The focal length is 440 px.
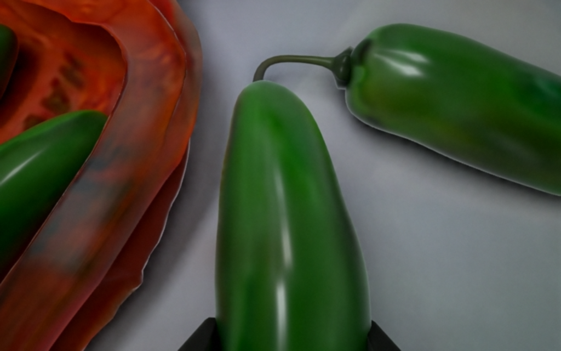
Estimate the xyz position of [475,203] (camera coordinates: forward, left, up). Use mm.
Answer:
(176, -78, -11)

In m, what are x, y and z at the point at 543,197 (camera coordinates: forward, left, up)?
(0.176, -0.105, -0.009)

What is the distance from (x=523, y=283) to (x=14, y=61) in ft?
0.708

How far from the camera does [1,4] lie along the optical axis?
189 mm

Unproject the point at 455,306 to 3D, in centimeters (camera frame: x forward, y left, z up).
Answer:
(16.8, -6.7, -5.0)

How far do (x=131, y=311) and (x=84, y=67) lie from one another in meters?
0.099

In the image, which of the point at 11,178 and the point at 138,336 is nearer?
the point at 11,178

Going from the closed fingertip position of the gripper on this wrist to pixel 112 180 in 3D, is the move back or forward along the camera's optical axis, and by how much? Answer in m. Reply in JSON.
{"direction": "forward", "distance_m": 0.025}

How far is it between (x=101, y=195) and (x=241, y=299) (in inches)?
2.49

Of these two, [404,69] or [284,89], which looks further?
[404,69]

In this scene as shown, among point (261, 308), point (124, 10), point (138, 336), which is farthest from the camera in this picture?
point (138, 336)

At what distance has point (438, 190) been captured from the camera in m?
0.177

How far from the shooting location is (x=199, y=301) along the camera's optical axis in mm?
169

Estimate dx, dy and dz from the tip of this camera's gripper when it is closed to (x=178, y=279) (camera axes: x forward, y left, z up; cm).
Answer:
(6.5, 4.2, -0.1)

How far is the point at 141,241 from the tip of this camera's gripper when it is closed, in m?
0.070

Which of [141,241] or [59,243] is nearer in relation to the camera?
[59,243]

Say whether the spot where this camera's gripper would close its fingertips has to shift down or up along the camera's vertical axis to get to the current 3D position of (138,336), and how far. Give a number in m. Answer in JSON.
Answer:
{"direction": "down", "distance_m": 0.022}

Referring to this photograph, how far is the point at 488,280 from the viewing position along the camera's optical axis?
169mm

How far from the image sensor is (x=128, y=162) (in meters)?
0.133

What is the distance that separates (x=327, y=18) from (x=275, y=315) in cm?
14.6

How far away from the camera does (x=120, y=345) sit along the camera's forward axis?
166 millimetres

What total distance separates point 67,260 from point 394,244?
0.116 m

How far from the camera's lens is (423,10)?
193 mm

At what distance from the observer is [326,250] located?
0.092 metres

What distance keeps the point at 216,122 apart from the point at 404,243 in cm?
9.1

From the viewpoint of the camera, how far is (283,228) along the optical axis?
92mm

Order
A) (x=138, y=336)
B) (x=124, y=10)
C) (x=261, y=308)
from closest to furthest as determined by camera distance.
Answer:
(x=261, y=308) < (x=124, y=10) < (x=138, y=336)
